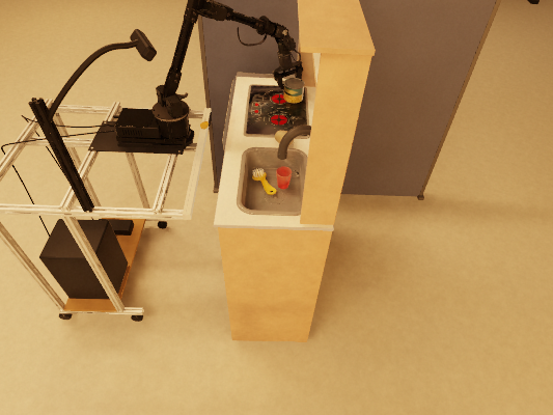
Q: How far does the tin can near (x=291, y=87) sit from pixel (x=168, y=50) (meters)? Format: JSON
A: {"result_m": 2.00}
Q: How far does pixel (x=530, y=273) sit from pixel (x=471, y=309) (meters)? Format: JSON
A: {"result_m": 0.37}
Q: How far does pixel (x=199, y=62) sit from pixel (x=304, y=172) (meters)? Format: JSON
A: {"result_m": 2.04}
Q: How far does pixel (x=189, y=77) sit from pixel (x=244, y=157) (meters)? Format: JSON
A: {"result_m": 1.79}
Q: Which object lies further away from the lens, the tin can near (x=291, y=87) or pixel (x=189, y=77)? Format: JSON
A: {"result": "pixel (x=189, y=77)"}
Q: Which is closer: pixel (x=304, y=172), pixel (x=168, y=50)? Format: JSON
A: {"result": "pixel (x=304, y=172)"}
